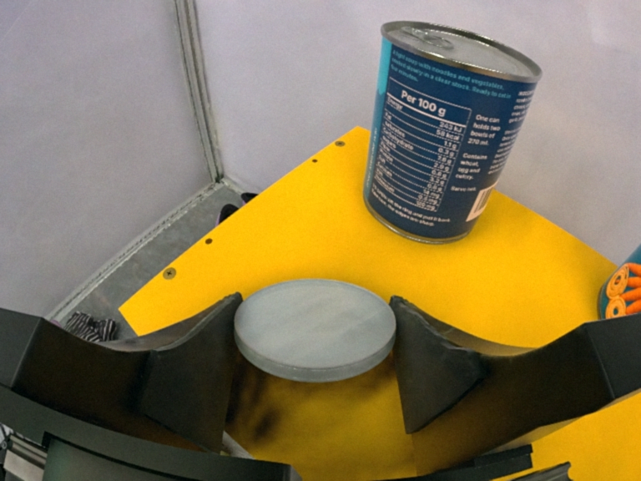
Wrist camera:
The blue can seen at (434, 111) appears at a camera distance of 127mm.
The spot at pixel (284, 159) appears at a camera distance of 610mm.
The spot at pixel (243, 118) appears at a camera distance of 610mm.
The spot at pixel (557, 70) appears at a camera distance of 227mm.
The spot at pixel (199, 137) appears at a camera distance of 700mm.
The spot at pixel (231, 230) appears at a camera distance of 194mm.
